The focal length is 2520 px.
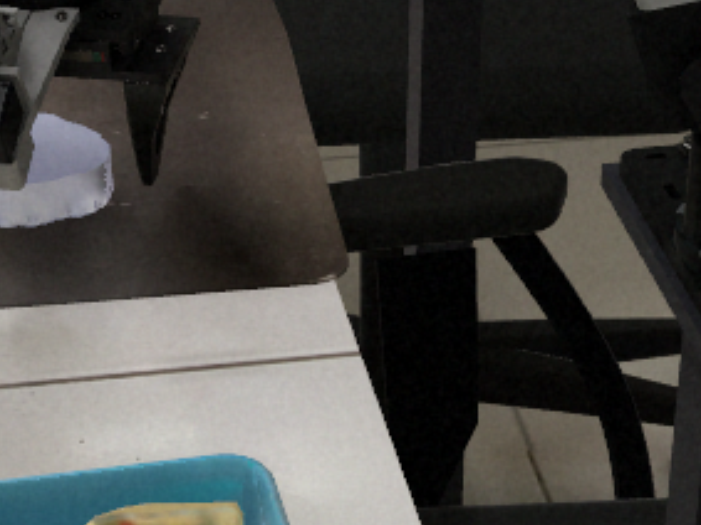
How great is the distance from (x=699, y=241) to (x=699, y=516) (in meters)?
0.149

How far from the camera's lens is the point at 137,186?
1.255 m

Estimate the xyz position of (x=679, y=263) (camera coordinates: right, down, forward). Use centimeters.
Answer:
(15.0, 0.1, 116.1)

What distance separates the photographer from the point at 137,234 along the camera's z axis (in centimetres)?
121.5

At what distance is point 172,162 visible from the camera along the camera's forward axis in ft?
4.189

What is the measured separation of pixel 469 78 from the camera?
1.786m

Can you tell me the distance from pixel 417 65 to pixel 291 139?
0.501 metres

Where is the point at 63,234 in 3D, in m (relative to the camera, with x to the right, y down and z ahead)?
(-0.139, -0.014, 1.214)

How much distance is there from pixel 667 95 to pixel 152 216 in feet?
0.891

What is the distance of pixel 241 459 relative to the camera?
95.4cm

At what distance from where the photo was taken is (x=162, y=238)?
1.211 meters

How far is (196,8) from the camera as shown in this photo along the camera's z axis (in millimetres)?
1432

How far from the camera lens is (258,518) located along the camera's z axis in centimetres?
95.8

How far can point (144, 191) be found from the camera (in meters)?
1.250

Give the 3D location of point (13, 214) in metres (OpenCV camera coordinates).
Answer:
(-0.162, -0.023, 1.206)
